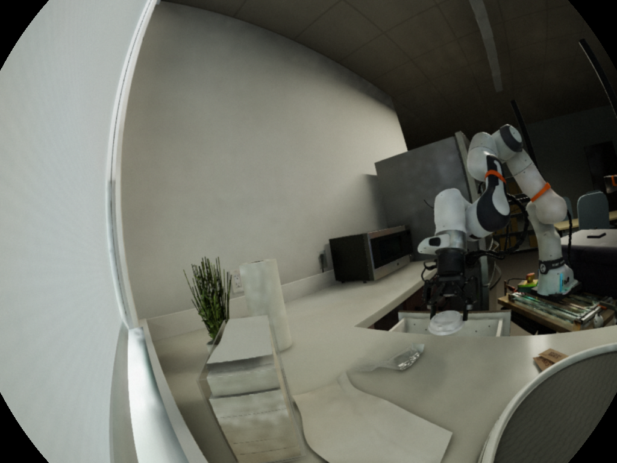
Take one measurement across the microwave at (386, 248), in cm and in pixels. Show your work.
Physical size ≈ 27.6 cm
Opposite edges: (383, 229), (390, 272)
Size in pixels = √((390 - 383)² + (272 - 229)²) = 44 px
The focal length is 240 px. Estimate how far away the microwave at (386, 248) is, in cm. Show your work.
Distance from the camera = focal length · physical size / size in pixels = 240 · 27.6 / 44 = 150.5 cm
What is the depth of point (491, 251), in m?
0.480
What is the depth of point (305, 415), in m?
0.341
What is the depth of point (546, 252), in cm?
60.2
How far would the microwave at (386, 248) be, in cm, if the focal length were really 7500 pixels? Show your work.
Distance from the camera = focal length · physical size / size in pixels = 7500 · 27.6 / 44 = 4704.5 cm
